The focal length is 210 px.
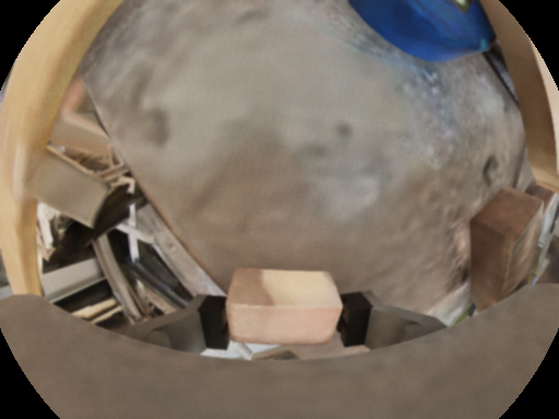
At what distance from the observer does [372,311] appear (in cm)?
6.3

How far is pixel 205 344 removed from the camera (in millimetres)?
65

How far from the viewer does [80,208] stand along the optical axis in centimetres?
7.7

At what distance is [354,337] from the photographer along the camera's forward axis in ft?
0.21

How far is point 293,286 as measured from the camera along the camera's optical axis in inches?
2.88

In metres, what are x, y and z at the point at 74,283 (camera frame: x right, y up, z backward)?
(-0.515, -0.186, -0.322)

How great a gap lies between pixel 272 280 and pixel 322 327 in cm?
2.6

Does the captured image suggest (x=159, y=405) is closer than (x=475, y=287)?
Yes

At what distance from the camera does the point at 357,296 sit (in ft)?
0.25

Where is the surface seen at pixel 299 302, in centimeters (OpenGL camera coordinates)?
(0.7, -3.1, -6.5)

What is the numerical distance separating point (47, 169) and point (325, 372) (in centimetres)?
13.9

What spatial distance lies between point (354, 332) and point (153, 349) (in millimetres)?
66

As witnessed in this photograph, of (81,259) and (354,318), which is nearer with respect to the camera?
(354,318)

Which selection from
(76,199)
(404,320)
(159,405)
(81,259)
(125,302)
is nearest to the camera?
(159,405)

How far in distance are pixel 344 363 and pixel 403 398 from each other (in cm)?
1.4

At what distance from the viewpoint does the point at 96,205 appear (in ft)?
0.28

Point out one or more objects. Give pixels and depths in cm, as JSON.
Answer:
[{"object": "small pale block", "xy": [289, 307], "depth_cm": 6.3}]

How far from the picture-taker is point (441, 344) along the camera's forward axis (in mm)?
27
